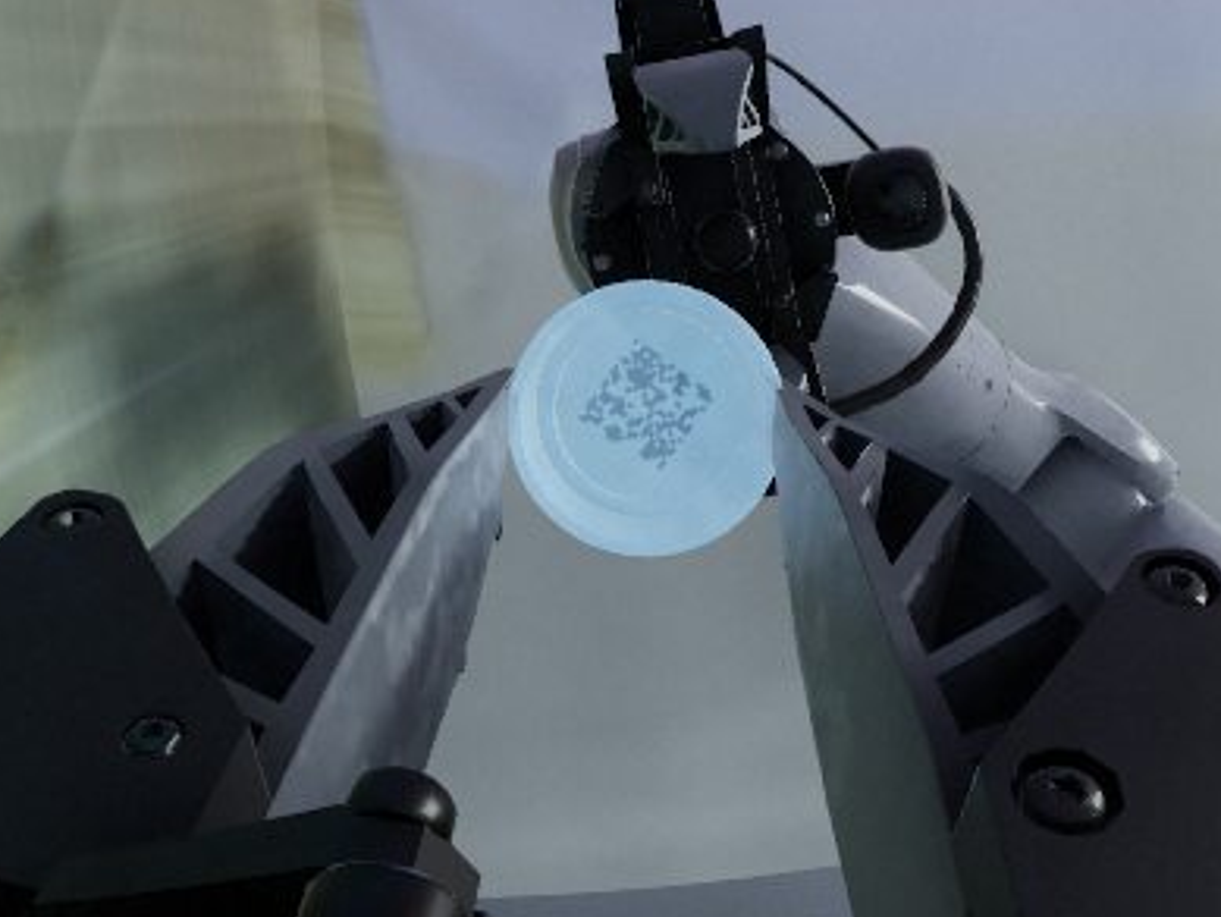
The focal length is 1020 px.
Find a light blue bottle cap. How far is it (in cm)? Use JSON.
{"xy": [635, 387], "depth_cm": 12.8}
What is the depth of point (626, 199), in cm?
26.0
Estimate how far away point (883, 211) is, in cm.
28.0
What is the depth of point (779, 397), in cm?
11.4
